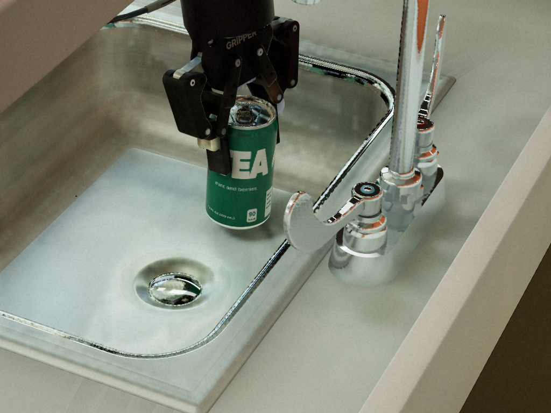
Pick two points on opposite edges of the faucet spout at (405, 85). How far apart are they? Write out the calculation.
Actual size ≈ 1.8 cm
Edge pixels: (396, 84), (421, 87)
Size in pixels = √((421 - 396)² + (87 - 84)²) = 25 px
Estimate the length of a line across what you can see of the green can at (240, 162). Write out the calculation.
Actual size ≈ 11.5 cm
Edge pixels: (235, 229), (246, 95)
Size in pixels = √((246 - 235)² + (229 - 95)²) = 134 px
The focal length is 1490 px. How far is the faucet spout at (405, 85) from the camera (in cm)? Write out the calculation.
Distance = focal length × actual size / size in pixels = 1490 × 1.8 / 25 = 107.3 cm
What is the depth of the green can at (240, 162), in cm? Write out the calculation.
Distance = focal length × actual size / size in pixels = 1490 × 11.5 / 134 = 127.9 cm
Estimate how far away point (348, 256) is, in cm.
104.8
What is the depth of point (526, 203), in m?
0.972
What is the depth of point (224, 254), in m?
1.269
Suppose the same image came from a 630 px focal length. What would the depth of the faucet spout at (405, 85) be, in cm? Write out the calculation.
Distance = focal length × actual size / size in pixels = 630 × 1.8 / 25 = 45.4 cm
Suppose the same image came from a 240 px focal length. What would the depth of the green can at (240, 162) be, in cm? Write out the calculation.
Distance = focal length × actual size / size in pixels = 240 × 11.5 / 134 = 20.6 cm
